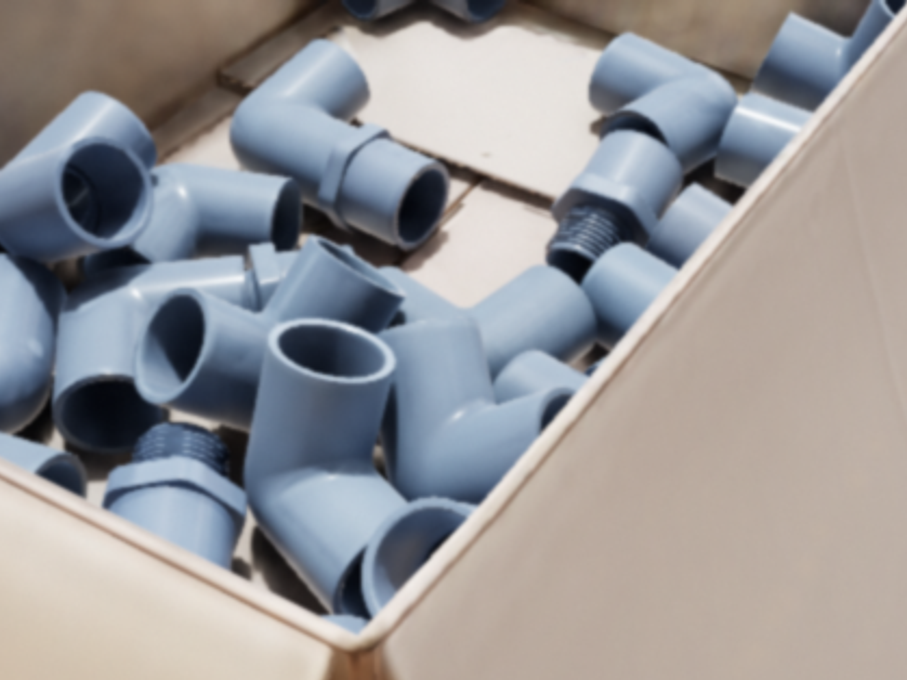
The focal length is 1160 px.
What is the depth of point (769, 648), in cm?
18.7
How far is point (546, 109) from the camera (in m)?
0.376
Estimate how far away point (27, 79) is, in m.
0.320
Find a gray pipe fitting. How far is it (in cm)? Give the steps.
Position in the image: (373, 167)
Edges: (327, 160), (441, 217)
Apparent span = √((441 - 327)² + (217 - 160)²) = 127 px
Real span ≈ 3.7 cm
Depth = focal length · real span / apparent span = 1160 · 3.7 / 127 = 33.8 cm
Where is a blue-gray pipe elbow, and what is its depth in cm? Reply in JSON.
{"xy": [288, 105], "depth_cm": 33.8}
